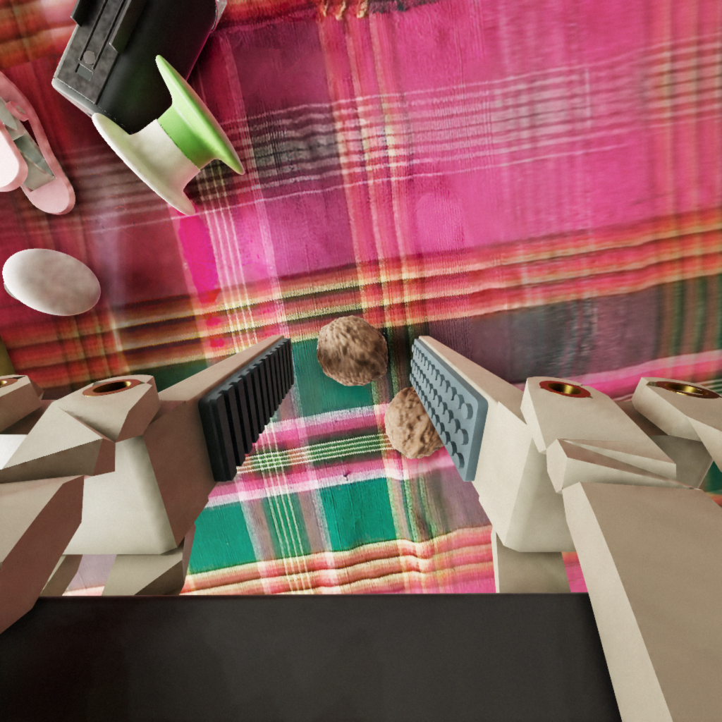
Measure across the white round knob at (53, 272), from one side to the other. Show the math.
Physical size: about 2.5 cm
Edges: (41, 311), (61, 252)
Size in pixels = sqrt((61 - 41)^2 + (311 - 252)^2) = 62 px
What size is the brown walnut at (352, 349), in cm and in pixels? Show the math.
Physical size: about 2.9 cm
Edges: (352, 315), (352, 385)
Size in pixels = 385 - 315 = 70 px
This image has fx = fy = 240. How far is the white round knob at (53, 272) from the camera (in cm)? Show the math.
Depth = focal length * physical size / size in pixels = 240 * 2.5 / 62 = 9.7 cm
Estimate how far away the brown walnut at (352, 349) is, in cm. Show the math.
Depth = focal length * physical size / size in pixels = 240 * 2.9 / 70 = 9.9 cm
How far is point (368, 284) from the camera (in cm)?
11.7
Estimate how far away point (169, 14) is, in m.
0.086
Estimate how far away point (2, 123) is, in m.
0.089
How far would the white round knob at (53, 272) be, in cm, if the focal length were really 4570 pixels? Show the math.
Depth = focal length * physical size / size in pixels = 4570 * 2.5 / 62 = 184.3 cm
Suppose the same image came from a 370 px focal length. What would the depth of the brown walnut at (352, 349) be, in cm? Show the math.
Depth = focal length * physical size / size in pixels = 370 * 2.9 / 70 = 15.3 cm
